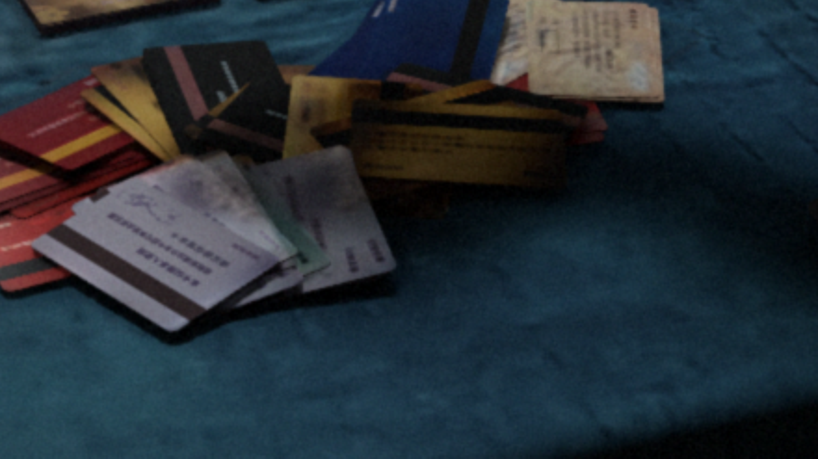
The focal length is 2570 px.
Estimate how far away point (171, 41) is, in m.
1.138
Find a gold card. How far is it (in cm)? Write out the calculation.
Pixel: (387, 138)
Edges: (349, 137), (565, 149)
Size in pixels = sqrt((565 - 349)**2 + (149 - 137)**2) = 216 px
Physical size ~ 8.6 cm
Distance from the camera = focal length * physical size / size in pixels = 2570 * 8.6 / 216 = 102.3 cm
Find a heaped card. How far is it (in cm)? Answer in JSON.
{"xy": [190, 255], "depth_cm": 95.8}
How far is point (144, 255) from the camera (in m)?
0.961
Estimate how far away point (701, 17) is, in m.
1.143
